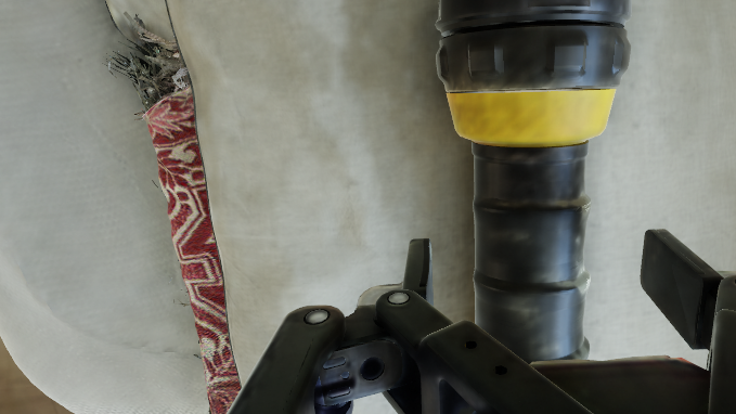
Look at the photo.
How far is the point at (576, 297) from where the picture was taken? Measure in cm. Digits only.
16.3
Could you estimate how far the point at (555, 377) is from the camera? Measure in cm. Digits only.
8.7
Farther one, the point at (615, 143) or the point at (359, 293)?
point at (359, 293)
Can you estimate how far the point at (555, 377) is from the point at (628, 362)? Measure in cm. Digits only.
1.6
